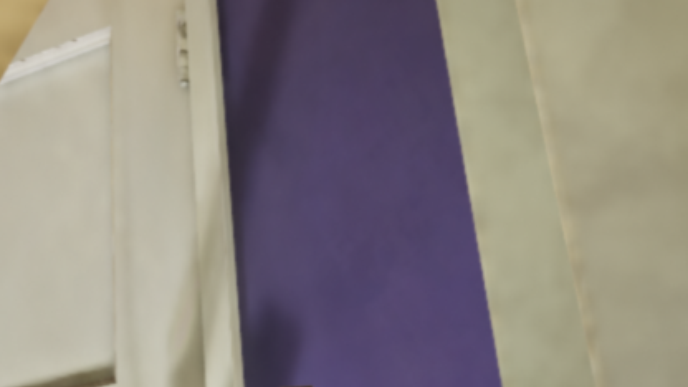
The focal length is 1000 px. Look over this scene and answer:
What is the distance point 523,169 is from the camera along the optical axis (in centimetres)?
30.4

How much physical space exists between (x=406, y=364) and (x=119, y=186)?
479 mm

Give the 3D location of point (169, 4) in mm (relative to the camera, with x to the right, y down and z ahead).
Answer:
(-239, -259, 1385)

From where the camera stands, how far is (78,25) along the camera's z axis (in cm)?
144.8

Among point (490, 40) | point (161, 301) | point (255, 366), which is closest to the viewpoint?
point (490, 40)

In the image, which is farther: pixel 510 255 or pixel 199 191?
pixel 199 191

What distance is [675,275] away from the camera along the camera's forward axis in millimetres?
147

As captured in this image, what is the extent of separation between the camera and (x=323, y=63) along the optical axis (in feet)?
4.065

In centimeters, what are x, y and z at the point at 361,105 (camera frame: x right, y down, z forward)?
(2.1, -10.6, 119.4)

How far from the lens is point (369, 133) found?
1.176 metres

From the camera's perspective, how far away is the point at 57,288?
1322mm

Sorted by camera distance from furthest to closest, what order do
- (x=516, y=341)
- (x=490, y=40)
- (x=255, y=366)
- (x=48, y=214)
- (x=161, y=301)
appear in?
1. (x=48, y=214)
2. (x=161, y=301)
3. (x=255, y=366)
4. (x=490, y=40)
5. (x=516, y=341)

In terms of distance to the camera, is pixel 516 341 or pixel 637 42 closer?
pixel 637 42

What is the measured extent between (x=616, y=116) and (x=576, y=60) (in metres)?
0.013

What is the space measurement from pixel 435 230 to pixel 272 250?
8.10 inches

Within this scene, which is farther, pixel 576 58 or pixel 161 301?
pixel 161 301

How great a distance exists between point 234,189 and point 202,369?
0.223 metres

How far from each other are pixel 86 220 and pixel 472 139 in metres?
1.095

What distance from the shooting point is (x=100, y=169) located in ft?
4.461

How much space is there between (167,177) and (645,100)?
115.8cm

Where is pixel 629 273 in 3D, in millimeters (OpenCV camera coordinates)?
(43, 12, 150)

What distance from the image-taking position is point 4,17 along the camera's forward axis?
0.371m

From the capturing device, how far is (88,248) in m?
1.322
